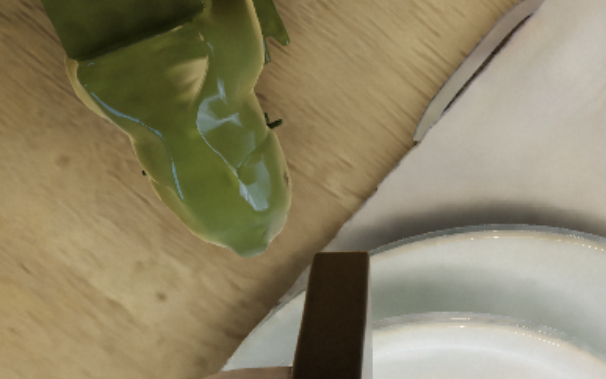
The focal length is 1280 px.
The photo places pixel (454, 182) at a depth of 340 mm.
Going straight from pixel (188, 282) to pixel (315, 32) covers 79 mm.
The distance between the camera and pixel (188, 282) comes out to 356 mm.
